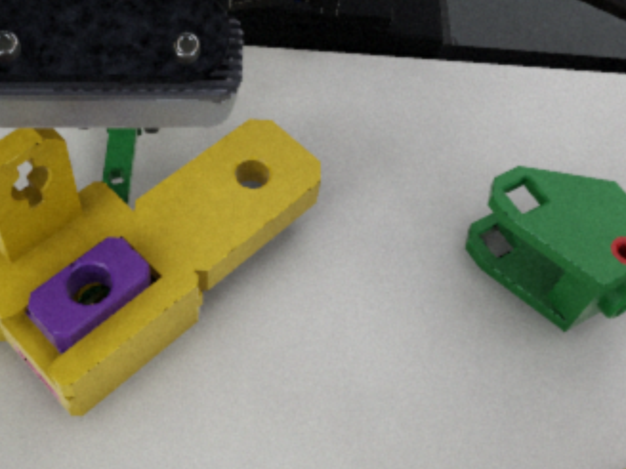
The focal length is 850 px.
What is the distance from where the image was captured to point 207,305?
362 millimetres

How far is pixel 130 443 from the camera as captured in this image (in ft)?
1.080

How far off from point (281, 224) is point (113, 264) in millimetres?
76

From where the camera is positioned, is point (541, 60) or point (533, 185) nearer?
point (533, 185)

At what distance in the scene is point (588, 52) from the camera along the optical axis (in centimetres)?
151.3

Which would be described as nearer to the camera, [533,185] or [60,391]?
[60,391]

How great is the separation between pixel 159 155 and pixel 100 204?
0.210 ft

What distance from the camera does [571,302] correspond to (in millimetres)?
359

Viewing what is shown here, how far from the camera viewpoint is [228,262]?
343 millimetres

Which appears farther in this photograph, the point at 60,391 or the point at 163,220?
the point at 163,220

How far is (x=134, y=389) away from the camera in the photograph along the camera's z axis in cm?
34.0

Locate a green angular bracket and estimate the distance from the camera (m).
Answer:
(588, 258), 0.342 m

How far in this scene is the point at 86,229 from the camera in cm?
33.5

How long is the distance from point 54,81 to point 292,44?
25.0 cm

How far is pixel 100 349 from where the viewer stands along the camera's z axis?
311mm

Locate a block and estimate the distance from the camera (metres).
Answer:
[126, 265], 0.319 metres

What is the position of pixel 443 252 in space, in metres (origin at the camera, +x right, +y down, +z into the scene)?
(0.059, 0.008, 0.388)

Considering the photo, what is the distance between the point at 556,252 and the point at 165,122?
18.1cm

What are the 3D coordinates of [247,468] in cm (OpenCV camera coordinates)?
(-2.6, 8.9, 33.0)
